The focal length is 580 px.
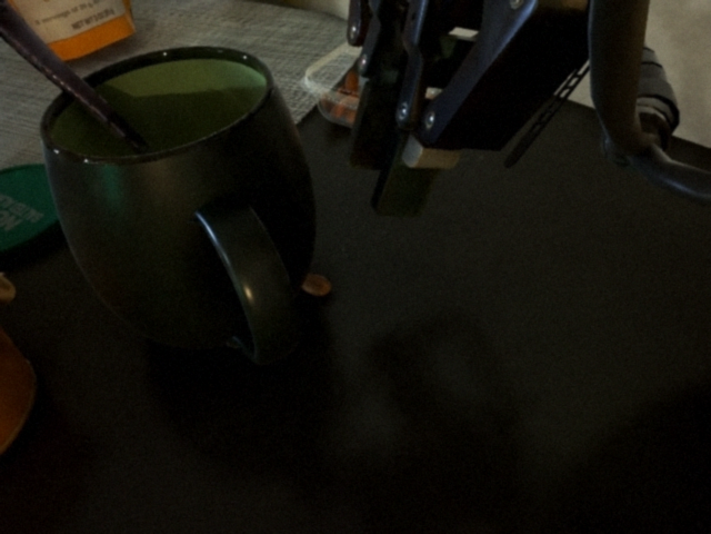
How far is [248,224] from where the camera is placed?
190 millimetres

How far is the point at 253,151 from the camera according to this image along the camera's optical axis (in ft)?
0.66

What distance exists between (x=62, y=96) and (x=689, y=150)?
13.65 inches

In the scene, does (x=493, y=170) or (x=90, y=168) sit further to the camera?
(x=493, y=170)

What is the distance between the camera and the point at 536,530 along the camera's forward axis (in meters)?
0.20

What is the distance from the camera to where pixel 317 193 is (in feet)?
1.16

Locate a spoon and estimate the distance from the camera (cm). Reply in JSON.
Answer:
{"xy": [11, 33], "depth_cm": 21.2}

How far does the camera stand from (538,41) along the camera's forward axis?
0.15m

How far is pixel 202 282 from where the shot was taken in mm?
213

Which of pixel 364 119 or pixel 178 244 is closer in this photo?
pixel 178 244

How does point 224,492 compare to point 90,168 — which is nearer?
point 90,168

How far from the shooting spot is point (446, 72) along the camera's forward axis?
0.20 metres

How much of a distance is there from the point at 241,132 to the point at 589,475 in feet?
0.58

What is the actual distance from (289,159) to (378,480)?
125 millimetres

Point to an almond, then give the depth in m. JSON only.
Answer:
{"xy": [311, 284], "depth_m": 0.287}

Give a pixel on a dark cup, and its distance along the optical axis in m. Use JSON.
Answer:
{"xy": [216, 229], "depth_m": 0.189}

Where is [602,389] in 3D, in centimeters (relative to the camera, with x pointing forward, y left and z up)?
(24.0, -10.2, -5.1)

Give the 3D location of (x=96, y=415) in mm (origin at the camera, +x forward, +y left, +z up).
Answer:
(248, 111, -63)

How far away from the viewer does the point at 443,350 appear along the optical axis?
0.854 ft

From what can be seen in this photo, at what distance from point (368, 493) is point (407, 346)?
7.0cm
